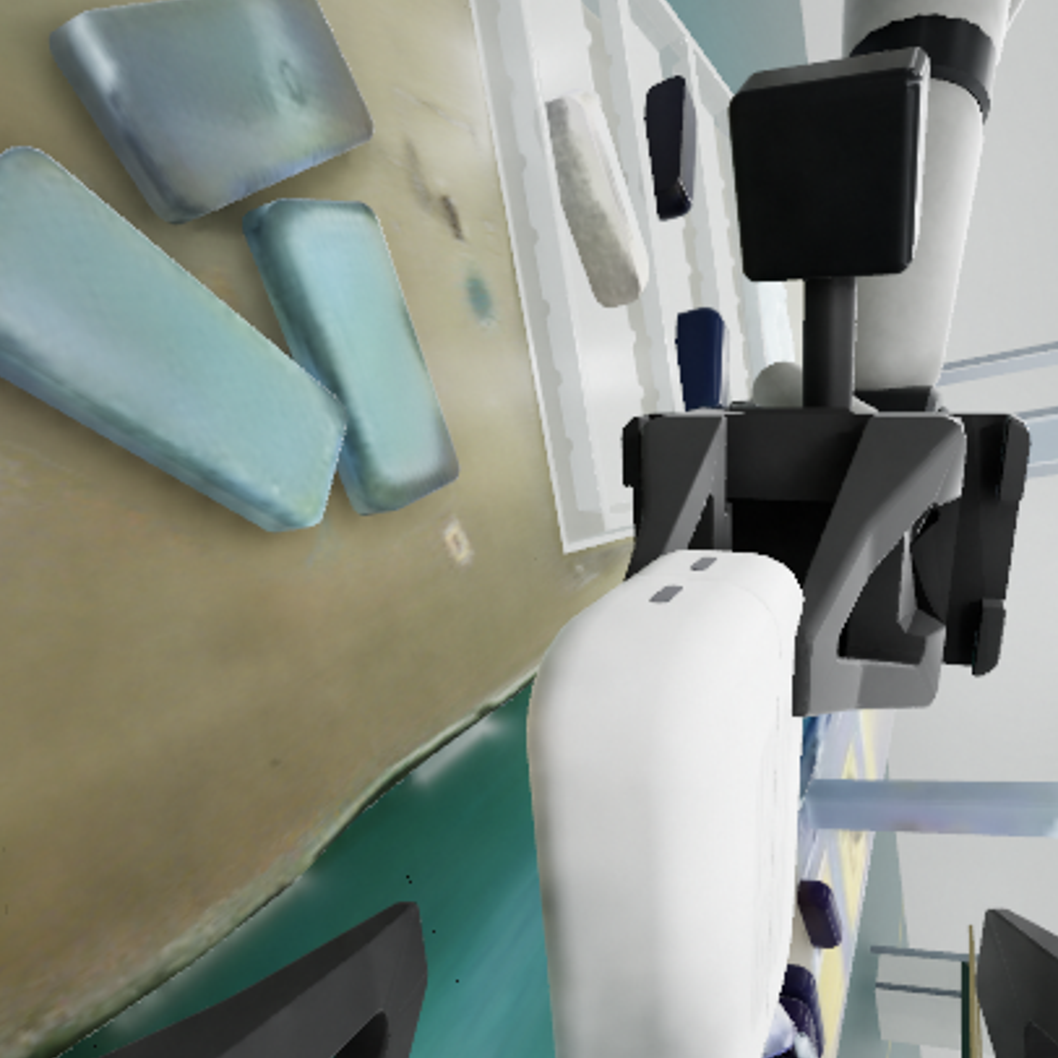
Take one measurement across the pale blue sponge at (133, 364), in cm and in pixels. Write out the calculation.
Physical size ≈ 4.1 cm
Edge pixels: (96, 430), (187, 273)
Size in the image = √((187 - 96)² + (430 - 273)²) = 181 px
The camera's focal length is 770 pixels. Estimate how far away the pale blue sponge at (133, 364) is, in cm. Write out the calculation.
Distance from the camera = focal length × physical size / size in the image = 770 × 4.1 / 181 = 17.4 cm
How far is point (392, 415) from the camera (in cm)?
23.0
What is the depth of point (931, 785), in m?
0.757
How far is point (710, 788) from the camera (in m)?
0.087
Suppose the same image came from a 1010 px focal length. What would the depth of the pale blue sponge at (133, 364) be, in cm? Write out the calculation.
Distance from the camera = focal length × physical size / size in the image = 1010 × 4.1 / 181 = 22.9 cm
